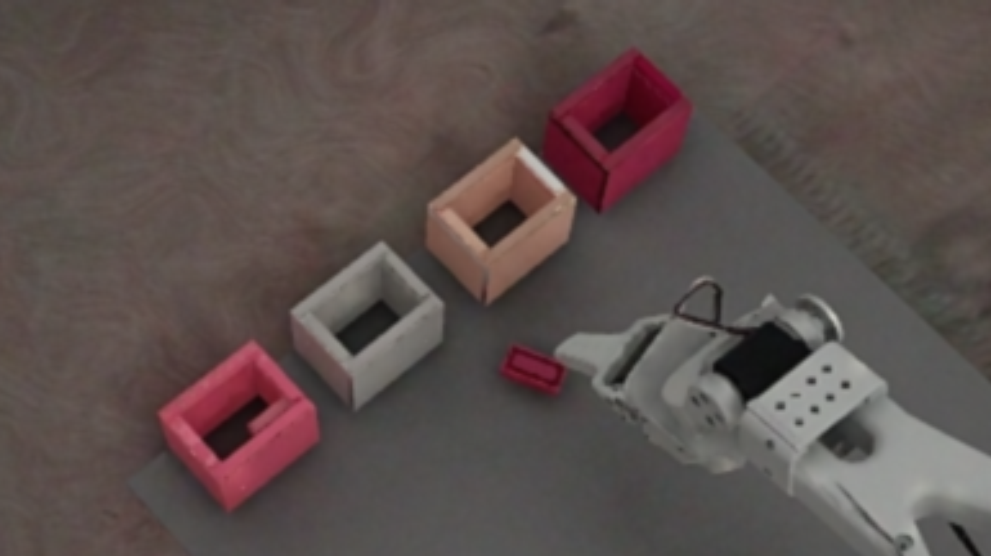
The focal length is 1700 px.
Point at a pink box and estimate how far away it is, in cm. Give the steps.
Position in the image: (266, 446)
Opposite edges: (188, 466), (293, 382)
Span in the image = sqrt((293 - 188)^2 + (466 - 382)^2) = 134 px
Physical span: about 6.9 cm
Distance from the camera = focal length * physical span / span in the image = 1700 * 6.9 / 134 = 87.5 cm
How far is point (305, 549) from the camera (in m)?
0.871
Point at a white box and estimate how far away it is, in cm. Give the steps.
Position in the image: (395, 351)
Opposite edges: (314, 367), (422, 281)
Span in the image = sqrt((422 - 314)^2 + (367 - 281)^2) = 138 px
Physical span: about 7.5 cm
Distance from the camera = focal length * physical span / span in the image = 1700 * 7.5 / 138 = 92.4 cm
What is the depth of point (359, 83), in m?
0.969
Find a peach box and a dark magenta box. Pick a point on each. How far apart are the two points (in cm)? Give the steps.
Peach box: pixel (487, 271), depth: about 88.1 cm
Dark magenta box: pixel (575, 153), depth: about 91.5 cm
Offset in the image plane: about 8.3 cm
Depth offset = 91.5 - 88.1 = 3.4 cm
Total distance = sqrt(offset in the image plane^2 + depth offset^2) = sqrt(8.3^2 + 3.4^2) = 9.0 cm
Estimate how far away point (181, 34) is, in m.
0.975
